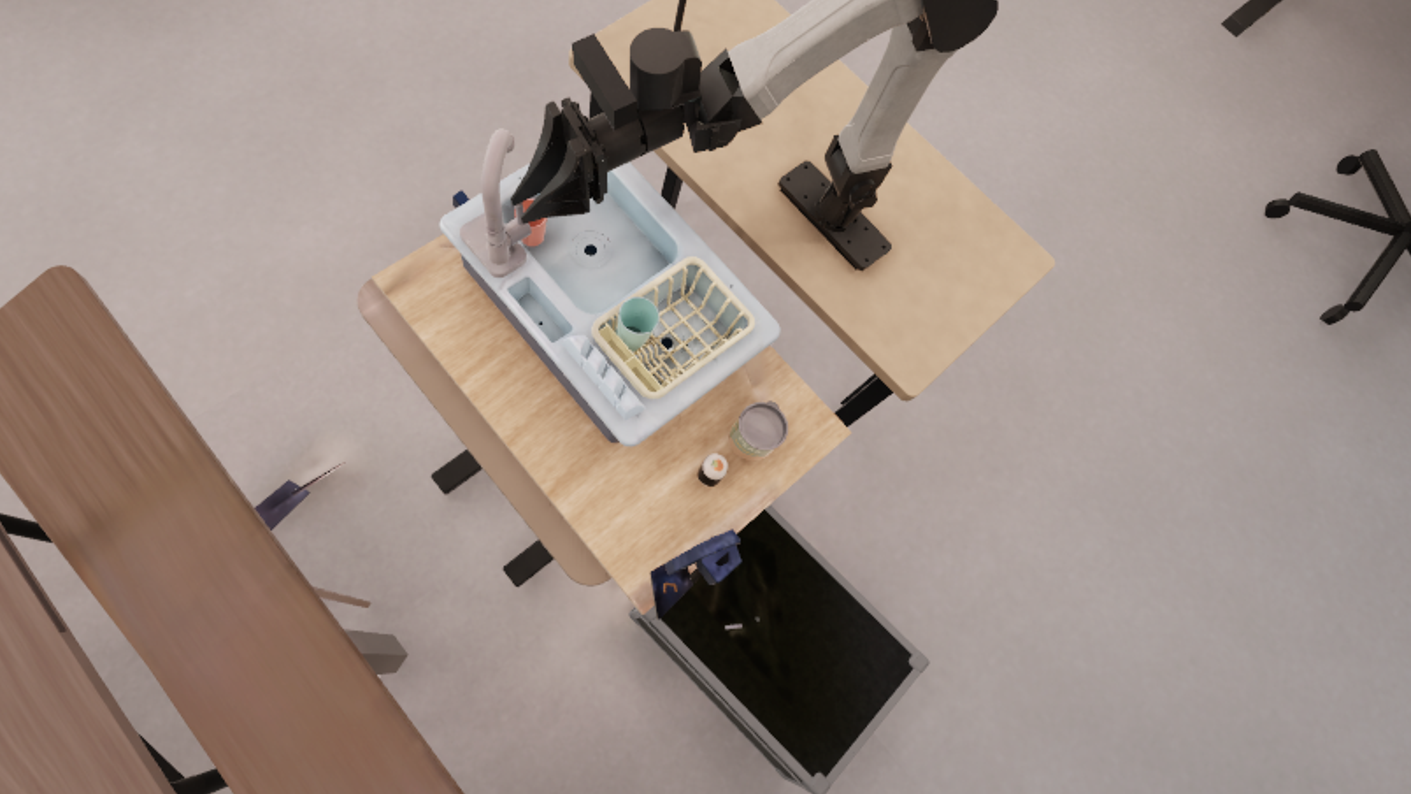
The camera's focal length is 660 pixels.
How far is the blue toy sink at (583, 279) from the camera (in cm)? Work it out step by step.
Actual span ≈ 27.2 cm
Edge pixels: (519, 333), (672, 205)
Span in the image = sqrt((672 - 519)^2 + (333 - 205)^2) = 199 px
Distance from the camera = focal length * actual span / span in the image = 660 * 27.2 / 199 = 90.2 cm
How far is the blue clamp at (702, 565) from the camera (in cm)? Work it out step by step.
Actual span ≈ 13.0 cm
Edge pixels: (653, 596), (740, 542)
Span in the image = sqrt((740 - 653)^2 + (596 - 542)^2) = 102 px
Distance from the camera = focal length * actual span / span in the image = 660 * 13.0 / 102 = 84.1 cm
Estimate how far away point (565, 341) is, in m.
0.813
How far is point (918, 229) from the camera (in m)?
1.065
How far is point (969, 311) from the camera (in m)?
1.032
